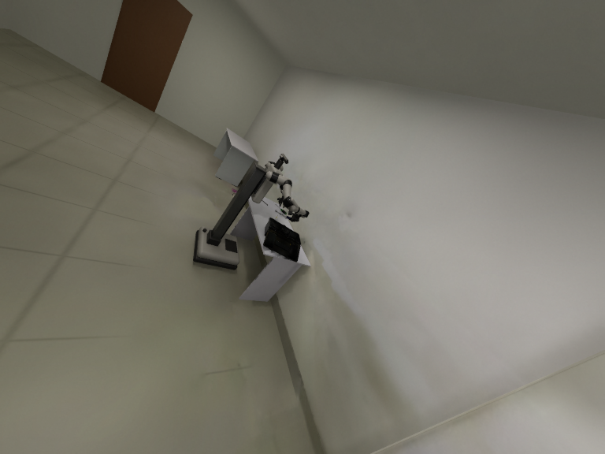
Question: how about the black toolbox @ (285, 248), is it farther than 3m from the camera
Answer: no

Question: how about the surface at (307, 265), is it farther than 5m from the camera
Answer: no

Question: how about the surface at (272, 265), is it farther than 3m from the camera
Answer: no

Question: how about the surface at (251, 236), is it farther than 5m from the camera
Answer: no

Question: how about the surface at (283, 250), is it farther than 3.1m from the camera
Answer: no

